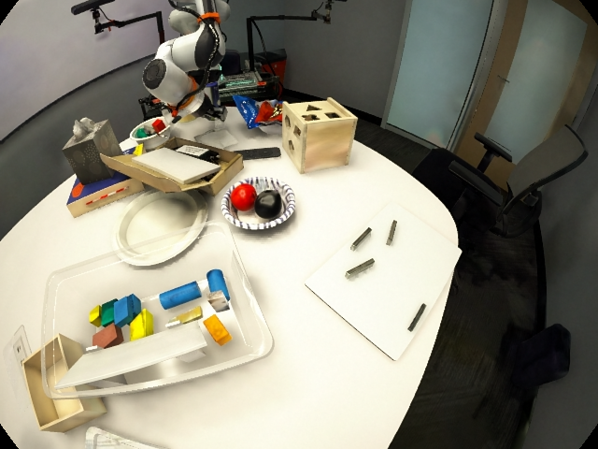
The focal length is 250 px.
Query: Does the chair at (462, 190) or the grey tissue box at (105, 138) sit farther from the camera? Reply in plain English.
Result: Comparing the grey tissue box at (105, 138) and the chair at (462, 190), the more distant object is the chair.
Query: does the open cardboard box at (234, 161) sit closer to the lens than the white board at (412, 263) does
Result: No.
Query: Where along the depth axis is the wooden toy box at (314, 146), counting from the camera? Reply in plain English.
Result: From the lens, the wooden toy box at (314, 146) is about 55.5 cm away.
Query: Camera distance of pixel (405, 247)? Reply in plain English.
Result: The z-distance from the camera to pixel (405, 247) is 46.7 cm.
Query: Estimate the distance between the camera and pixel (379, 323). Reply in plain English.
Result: The distance between the camera and pixel (379, 323) comes out to 36.6 cm.
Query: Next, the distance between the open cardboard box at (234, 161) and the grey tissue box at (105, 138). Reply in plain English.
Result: The distance from the open cardboard box at (234, 161) to the grey tissue box at (105, 138) is 36.7 cm.
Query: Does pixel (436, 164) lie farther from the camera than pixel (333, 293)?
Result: Yes.
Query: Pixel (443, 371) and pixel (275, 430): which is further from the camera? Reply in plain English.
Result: Ranking pixel (443, 371) and pixel (275, 430) by depth, the farther comes out as pixel (443, 371).
